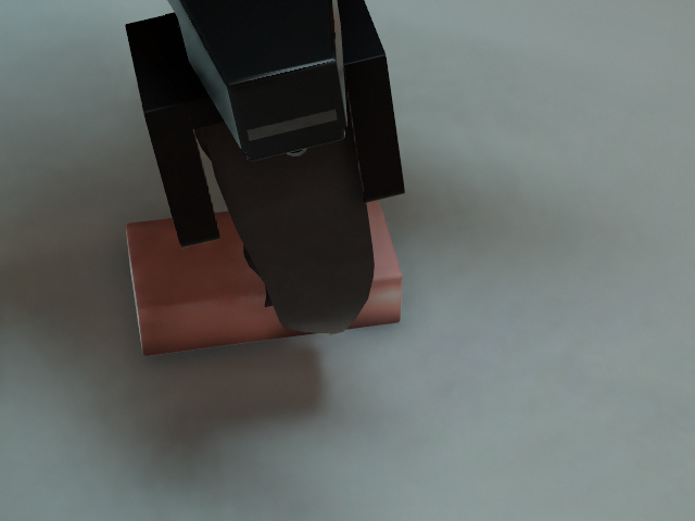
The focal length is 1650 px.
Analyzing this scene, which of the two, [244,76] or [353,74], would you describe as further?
[353,74]

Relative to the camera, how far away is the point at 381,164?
276 mm

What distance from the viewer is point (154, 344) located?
34.7 cm

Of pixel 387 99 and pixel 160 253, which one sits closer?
pixel 387 99

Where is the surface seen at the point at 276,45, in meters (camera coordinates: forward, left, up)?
(0.232, 0.010, 0.030)

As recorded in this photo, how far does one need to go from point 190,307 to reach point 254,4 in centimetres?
11.6

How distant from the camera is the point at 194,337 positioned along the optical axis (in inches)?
13.69

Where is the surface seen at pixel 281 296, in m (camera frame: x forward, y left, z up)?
(0.299, 0.012, -0.007)

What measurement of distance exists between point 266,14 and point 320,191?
0.166 ft

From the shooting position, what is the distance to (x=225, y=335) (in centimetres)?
34.9

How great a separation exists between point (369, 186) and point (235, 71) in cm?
5.4

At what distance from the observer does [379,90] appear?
26.5 centimetres

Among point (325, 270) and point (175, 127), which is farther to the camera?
point (325, 270)

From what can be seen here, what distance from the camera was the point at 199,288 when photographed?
0.344 metres

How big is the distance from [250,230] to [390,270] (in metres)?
0.070

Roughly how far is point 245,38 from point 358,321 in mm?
130

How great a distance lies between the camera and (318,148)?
273mm

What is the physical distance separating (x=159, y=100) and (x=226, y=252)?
0.313ft

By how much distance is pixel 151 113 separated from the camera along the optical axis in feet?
0.847

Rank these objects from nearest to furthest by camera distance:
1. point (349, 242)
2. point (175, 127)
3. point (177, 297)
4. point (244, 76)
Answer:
point (244, 76) → point (175, 127) → point (349, 242) → point (177, 297)

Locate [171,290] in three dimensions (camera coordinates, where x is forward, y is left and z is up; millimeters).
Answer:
(343, 37, -6)

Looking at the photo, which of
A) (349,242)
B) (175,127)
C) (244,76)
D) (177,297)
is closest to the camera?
(244,76)

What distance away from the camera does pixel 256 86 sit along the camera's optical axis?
22.9cm
